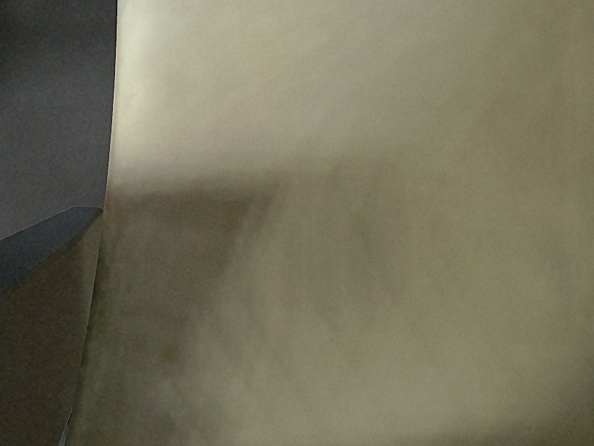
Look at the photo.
the point at (367, 38) observed depth (inches): 4
lens-to-point at (316, 30) distance (inches): 4
the point at (570, 179) distance to camera (inches): 4
d(the point at (243, 387), the point at (570, 179)) (inches): 2
the point at (116, 98) camera range (inches): 4
